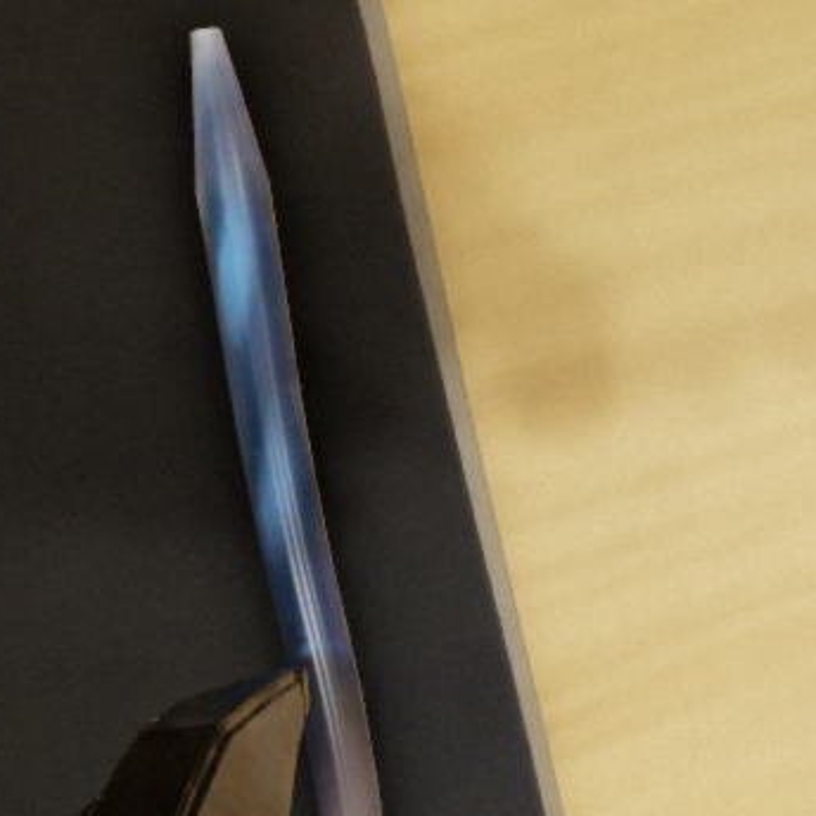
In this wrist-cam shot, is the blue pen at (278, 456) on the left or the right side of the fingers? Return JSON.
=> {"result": "left"}
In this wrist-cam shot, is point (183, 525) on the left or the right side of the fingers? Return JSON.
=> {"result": "left"}
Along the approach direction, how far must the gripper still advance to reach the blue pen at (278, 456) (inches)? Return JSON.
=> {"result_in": 1.5}
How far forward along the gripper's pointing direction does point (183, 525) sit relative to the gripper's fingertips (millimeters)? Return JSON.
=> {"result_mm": 43}
